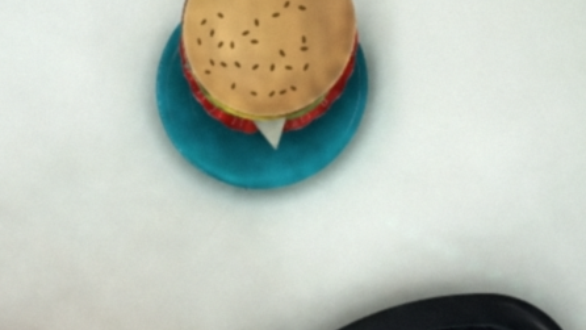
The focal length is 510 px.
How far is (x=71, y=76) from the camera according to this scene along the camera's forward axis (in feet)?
0.829

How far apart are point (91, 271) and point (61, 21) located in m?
0.131

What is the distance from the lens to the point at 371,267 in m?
0.256

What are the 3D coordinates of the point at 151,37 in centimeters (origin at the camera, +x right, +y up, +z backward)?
(-7.4, 6.5, -25.8)

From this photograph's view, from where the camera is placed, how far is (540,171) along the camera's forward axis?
266 millimetres

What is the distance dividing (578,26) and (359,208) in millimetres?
130

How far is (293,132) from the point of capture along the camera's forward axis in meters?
0.257

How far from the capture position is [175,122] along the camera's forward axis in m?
0.245

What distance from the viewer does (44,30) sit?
0.832ft

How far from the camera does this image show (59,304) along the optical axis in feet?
0.793

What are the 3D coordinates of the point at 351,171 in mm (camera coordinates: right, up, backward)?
(25, -4, -259)

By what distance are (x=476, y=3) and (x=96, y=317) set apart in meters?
0.240

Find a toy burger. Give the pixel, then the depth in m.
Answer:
(271, 21), 0.191 m

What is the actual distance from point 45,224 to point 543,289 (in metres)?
0.241

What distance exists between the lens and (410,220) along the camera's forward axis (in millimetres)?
259
